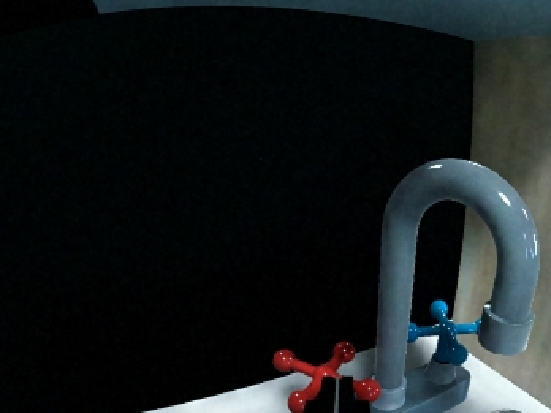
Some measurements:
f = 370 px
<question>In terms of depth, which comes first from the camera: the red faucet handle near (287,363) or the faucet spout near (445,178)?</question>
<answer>the faucet spout</answer>
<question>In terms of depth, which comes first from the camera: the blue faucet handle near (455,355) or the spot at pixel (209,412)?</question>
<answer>the blue faucet handle near (455,355)</answer>
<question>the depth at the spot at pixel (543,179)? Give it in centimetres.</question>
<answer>18.2 cm</answer>
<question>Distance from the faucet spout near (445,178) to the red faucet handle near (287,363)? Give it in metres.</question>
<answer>0.123 m</answer>
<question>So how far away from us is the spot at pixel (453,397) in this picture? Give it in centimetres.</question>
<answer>19.9 cm</answer>
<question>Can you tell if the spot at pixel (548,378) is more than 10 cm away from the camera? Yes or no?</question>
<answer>yes</answer>
